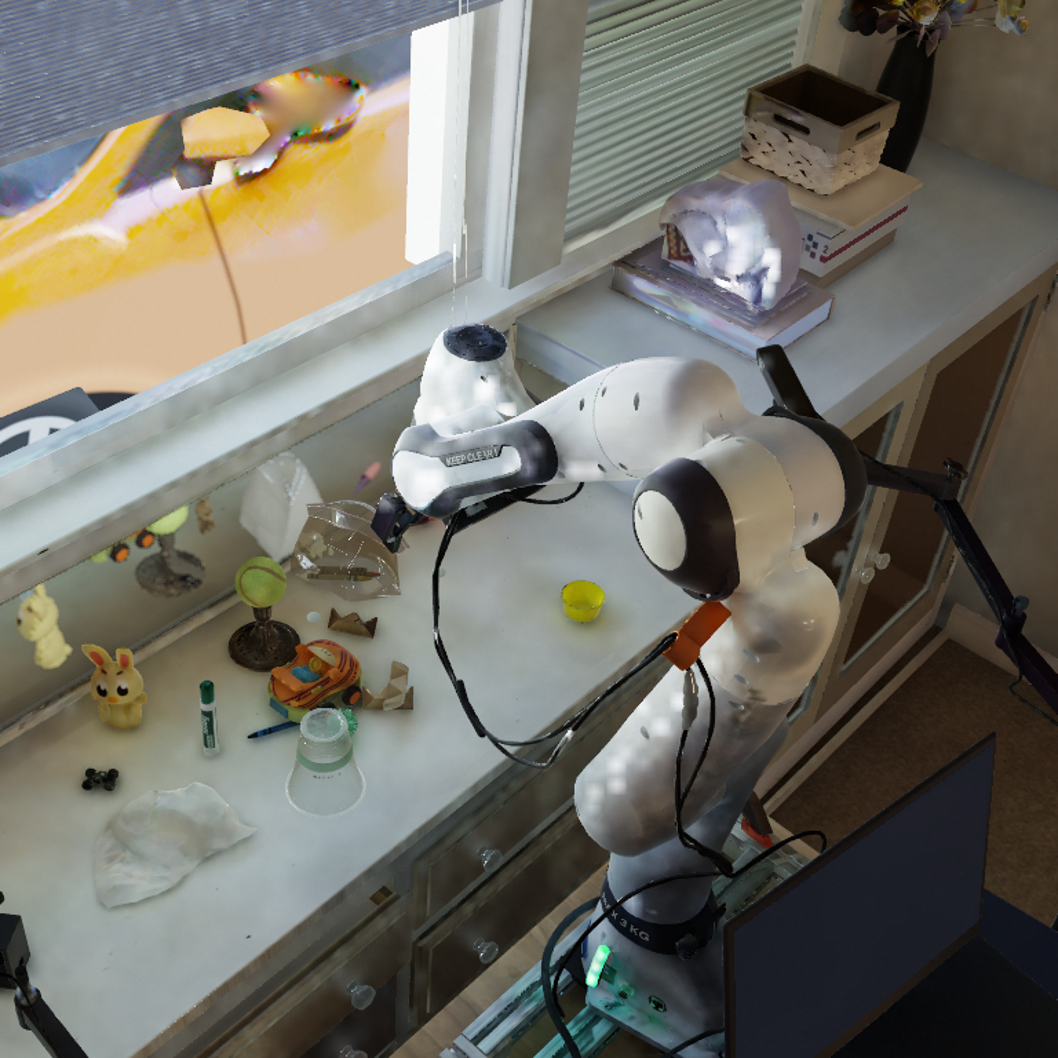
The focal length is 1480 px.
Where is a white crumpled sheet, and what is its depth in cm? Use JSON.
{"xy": [179, 834], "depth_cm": 167.4}
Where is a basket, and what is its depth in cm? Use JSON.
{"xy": [832, 113], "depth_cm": 240.7}
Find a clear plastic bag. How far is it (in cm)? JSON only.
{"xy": [340, 559], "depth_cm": 200.0}
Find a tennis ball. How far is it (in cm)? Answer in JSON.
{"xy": [261, 579], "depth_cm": 184.2}
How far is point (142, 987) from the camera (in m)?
1.554
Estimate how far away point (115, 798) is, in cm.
174.1
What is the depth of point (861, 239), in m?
2.339
